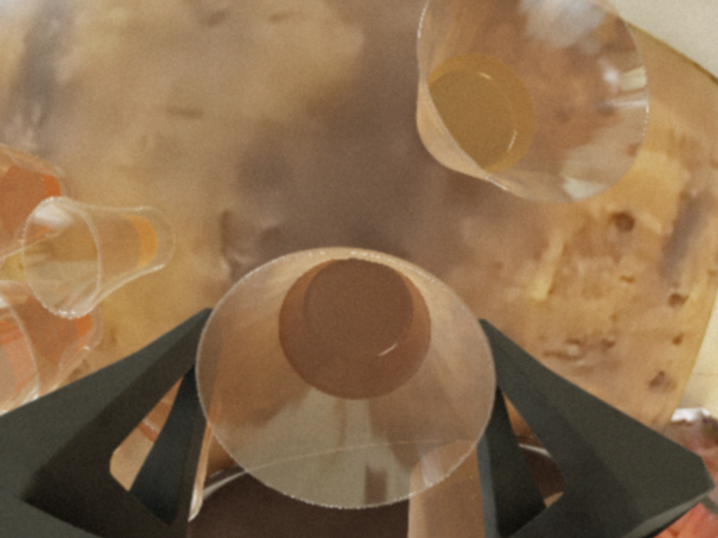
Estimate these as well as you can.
Question: How should I move — left/right, up/down — so the gripper aims at the glass at pixel (558, 126)?
[A] 8.5 cm to the right, 4.8 cm up
[B] 8.5 cm to the left, 4.8 cm up
[C] 8.5 cm to the left, 4.8 cm down
[D] 8.5 cm to the right, 4.8 cm down
Answer: A

Question: How do I get my jaws over to the shot glass at pixel (60, 244)? Need all three directions.
[A] 11.9 cm to the right, 1.2 cm up, 2.5 cm forward
[B] 11.9 cm to the left, 1.2 cm up, 2.5 cm forward
Answer: B

Question: Camera distance of the glass at pixel (558, 126)?
[A] 21.7 cm
[B] 13.8 cm
Answer: B

